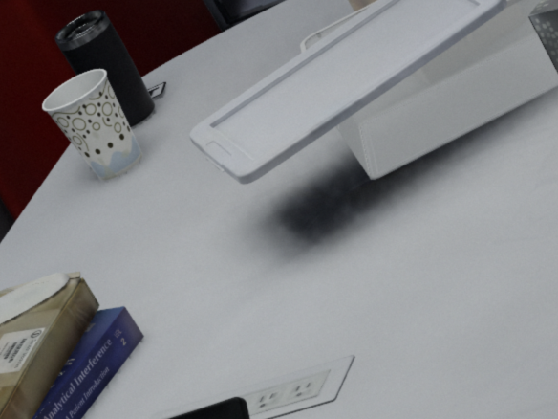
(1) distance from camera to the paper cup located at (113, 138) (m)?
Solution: around 3.44 metres
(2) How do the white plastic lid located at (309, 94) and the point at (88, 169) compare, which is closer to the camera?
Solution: the white plastic lid located at (309, 94)
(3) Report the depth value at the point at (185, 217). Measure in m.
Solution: around 3.24 metres
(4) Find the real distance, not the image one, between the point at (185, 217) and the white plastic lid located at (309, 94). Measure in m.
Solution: around 0.29 metres
